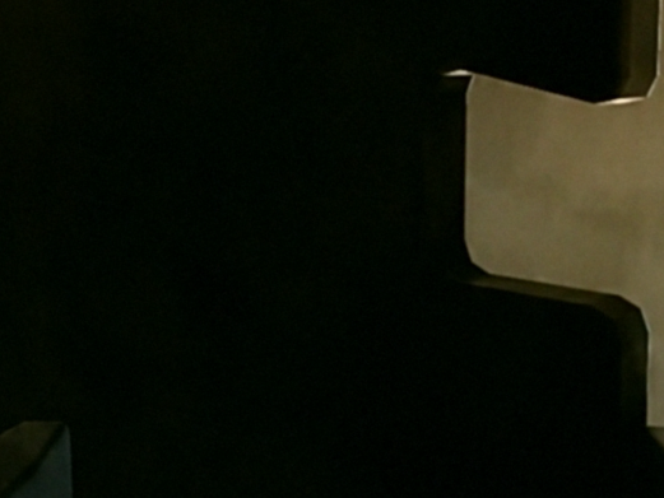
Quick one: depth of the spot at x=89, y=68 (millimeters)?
145 mm.
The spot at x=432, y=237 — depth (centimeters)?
11.4 cm.
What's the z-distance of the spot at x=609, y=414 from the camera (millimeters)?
102 mm.
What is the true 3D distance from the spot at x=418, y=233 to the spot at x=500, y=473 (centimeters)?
2.5 cm.
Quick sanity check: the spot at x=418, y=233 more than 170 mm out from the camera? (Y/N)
N.
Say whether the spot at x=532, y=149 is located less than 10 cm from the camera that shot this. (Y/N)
N.
